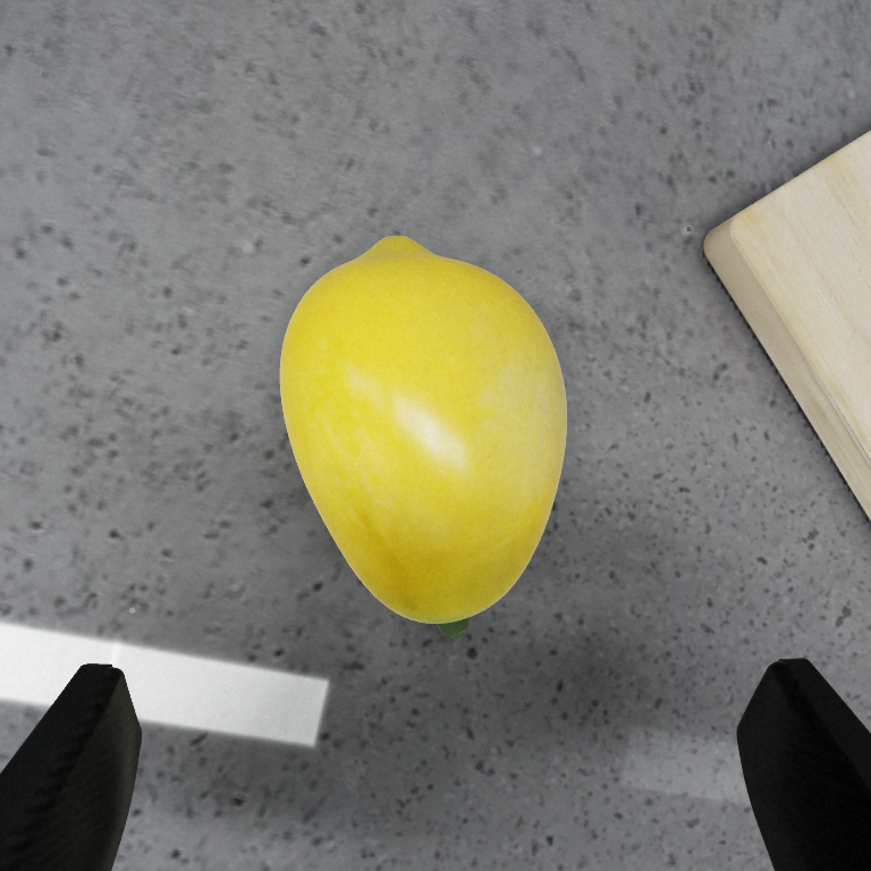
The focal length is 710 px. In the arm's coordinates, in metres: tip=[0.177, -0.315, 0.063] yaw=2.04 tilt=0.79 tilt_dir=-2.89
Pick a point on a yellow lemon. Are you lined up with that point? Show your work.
Yellow lemon: pixel (462, 391)
Going straight down, the gripper lands at: (370, 612)
Gap right in the picture ≈ 0.009 m
Gap up in the picture ≈ 0.050 m
Picture right, in the arm's axes = (cos(yaw), sin(yaw)) = (cos(2.04), sin(2.04)) = (-0.452, 0.892)
Picture up, in the arm's axes = (-sin(yaw), cos(yaw)) = (-0.892, -0.452)
Move = gap right × picture right + gap up × picture up = 0.009 × (-0.452, 0.892) + 0.050 × (-0.892, -0.452) = (-0.049, -0.015) m
Goal = tip + move = (0.177, -0.315) + (-0.049, -0.015) = (0.128, -0.330) m
Length of the move = √((-0.049)² + (-0.015)²) = 0.051 m
Lined up (within 0.02 m)? 0.051 ≥ 0.02, so no
